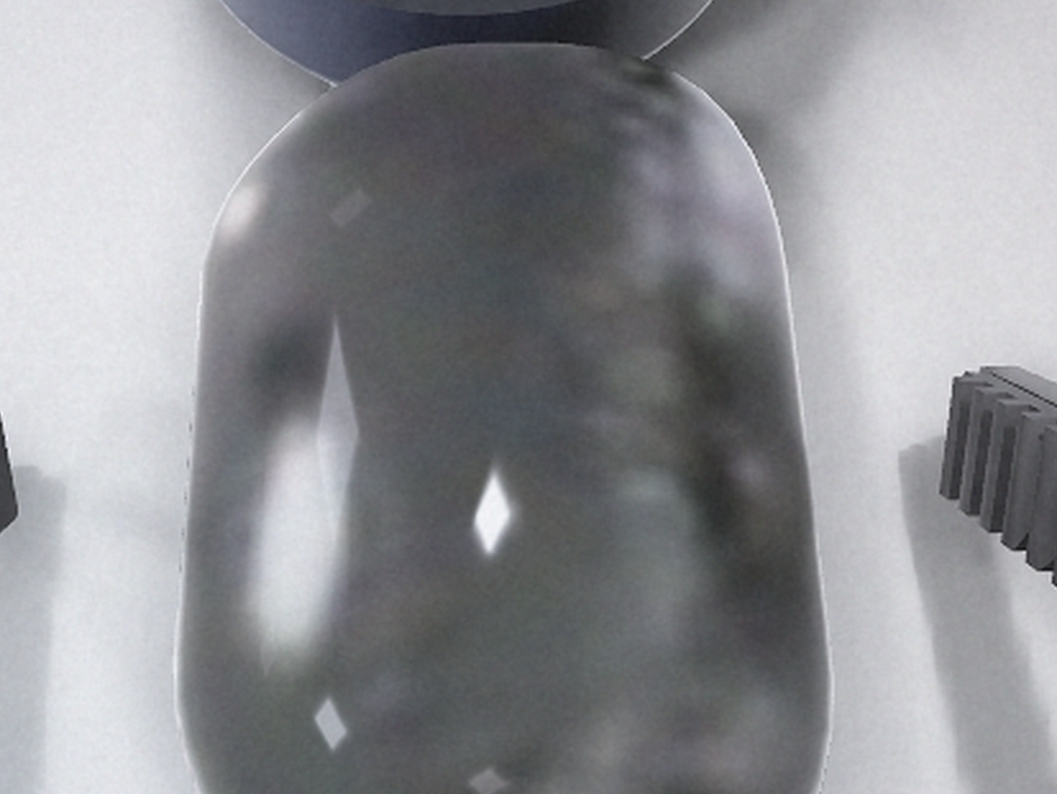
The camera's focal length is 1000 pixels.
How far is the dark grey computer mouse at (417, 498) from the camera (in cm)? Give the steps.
True size ≈ 5.6 cm
Opposite edges: (184, 498), (813, 498)
Size in the image = 813 - 184 = 629 px
Distance from the camera = focal length * true size / size in the image = 1000 * 5.6 / 629 = 8.9 cm
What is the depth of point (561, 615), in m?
0.079
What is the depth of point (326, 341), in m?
0.087
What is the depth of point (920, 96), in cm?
12.5
